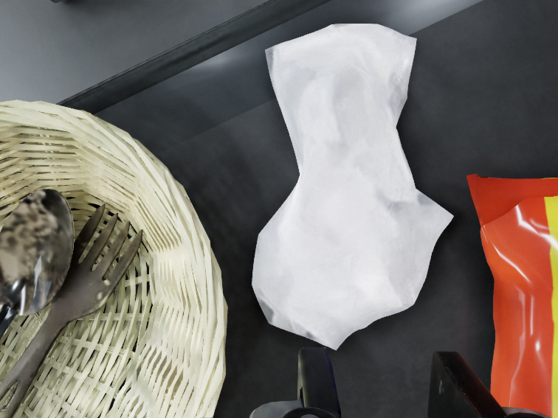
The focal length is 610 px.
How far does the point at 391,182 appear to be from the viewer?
239mm

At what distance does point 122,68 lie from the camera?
1050 millimetres

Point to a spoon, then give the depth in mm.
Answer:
[46,223], 248 mm

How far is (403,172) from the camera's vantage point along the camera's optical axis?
244 millimetres

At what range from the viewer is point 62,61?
105.0 centimetres

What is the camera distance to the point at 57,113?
20.6cm

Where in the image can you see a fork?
(91,293)

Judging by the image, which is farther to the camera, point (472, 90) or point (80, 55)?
point (80, 55)

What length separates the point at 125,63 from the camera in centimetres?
104.9

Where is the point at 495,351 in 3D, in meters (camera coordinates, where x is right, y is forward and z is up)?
(0.089, 0.251, -0.059)

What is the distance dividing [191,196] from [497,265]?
5.00 inches

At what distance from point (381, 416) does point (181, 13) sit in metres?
0.89

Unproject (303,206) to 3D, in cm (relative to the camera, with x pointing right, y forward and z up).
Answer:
(0.9, 22.0, 0.1)

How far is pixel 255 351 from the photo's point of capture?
27.2 centimetres

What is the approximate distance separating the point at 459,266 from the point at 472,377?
126 millimetres

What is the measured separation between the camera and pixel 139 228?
254 millimetres

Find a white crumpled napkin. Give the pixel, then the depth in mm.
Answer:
[379, 256], 236 mm

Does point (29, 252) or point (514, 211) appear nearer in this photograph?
point (514, 211)

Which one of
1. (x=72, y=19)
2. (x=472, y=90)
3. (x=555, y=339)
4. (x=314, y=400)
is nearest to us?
(x=314, y=400)

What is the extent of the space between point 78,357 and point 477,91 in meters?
0.21
